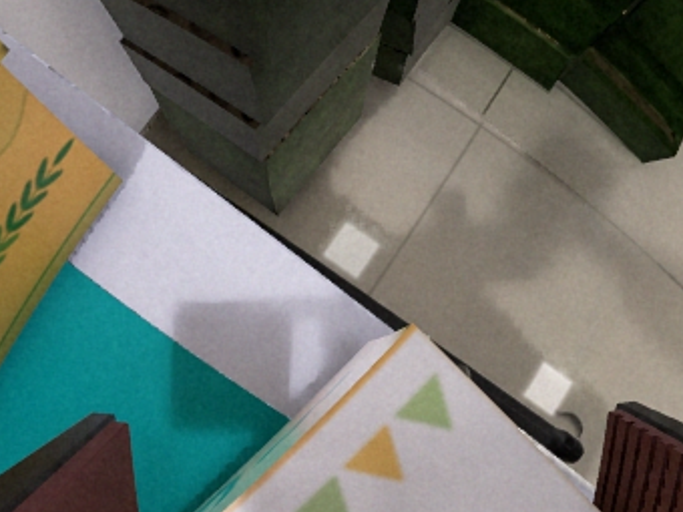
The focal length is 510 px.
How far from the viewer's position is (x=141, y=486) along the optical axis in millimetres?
130

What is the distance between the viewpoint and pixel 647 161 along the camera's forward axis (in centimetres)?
51.5

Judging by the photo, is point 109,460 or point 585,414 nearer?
point 109,460

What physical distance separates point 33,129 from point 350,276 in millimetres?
403

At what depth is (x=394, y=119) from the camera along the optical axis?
51.7 centimetres

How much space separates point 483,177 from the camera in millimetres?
513

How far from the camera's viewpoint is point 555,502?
71 millimetres

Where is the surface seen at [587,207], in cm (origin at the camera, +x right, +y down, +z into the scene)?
(26.9, -5.4, 51.6)

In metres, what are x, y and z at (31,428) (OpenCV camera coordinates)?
(-0.094, 0.052, 0.130)

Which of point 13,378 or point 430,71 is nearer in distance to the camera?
point 13,378

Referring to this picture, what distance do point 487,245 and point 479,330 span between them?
8.4cm

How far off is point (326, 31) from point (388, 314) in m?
0.27

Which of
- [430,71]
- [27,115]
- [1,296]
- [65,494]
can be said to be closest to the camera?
[65,494]

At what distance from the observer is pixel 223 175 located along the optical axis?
489 millimetres

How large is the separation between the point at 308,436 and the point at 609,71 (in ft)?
1.76

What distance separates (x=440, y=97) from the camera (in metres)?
0.53

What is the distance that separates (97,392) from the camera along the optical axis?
0.437ft

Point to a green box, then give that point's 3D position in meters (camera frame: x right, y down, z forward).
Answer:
(272, 171), at (-0.052, -0.064, 0.381)
